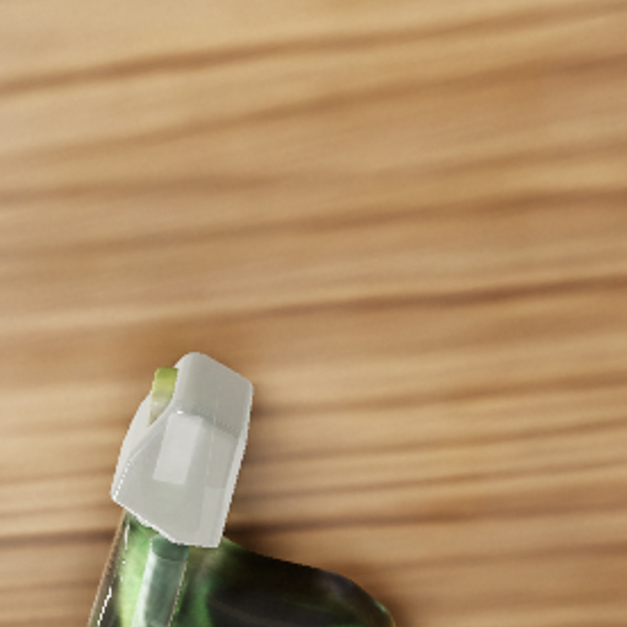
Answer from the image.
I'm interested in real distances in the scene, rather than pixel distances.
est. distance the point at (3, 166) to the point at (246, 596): 6.1 centimetres
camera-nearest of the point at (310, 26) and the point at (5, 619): the point at (310, 26)
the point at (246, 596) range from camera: 17.0 centimetres
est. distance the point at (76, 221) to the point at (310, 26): 3.4 centimetres
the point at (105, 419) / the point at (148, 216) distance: 2.9 centimetres
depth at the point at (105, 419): 16.6 centimetres
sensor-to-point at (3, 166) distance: 14.8 centimetres
